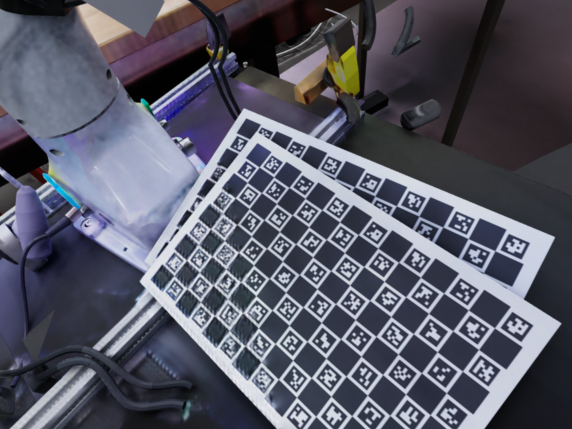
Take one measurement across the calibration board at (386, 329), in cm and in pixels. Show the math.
True span ~ 32.4 cm
Edges: (192, 187), (497, 410)
Span in the image = sqrt((497 - 192)**2 + (410 - 187)**2) = 378 px
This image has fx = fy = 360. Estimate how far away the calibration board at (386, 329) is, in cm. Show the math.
Distance = focal length * true span / span in the image = 360 * 32.4 / 378 = 30.9 cm
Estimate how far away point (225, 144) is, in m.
0.404
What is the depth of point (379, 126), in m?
0.481
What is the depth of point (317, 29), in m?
2.063
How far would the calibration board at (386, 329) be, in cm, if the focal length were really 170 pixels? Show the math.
Distance = focal length * true span / span in the image = 170 * 32.4 / 378 = 14.6 cm
